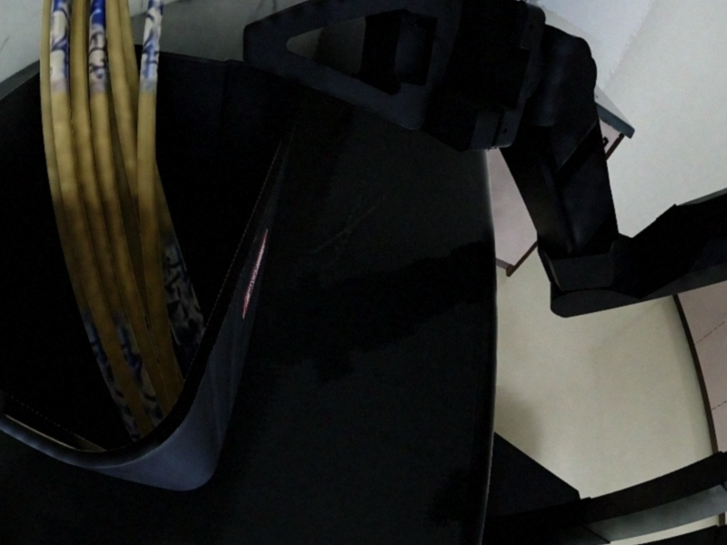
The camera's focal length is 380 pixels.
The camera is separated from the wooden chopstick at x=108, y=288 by 12cm.
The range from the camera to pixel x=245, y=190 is 18cm.
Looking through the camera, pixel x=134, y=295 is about 12cm away.
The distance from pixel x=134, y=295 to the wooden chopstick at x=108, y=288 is 1cm.
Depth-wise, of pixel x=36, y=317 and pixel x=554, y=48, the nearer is pixel x=36, y=317.
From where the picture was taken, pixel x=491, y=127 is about 14cm away.
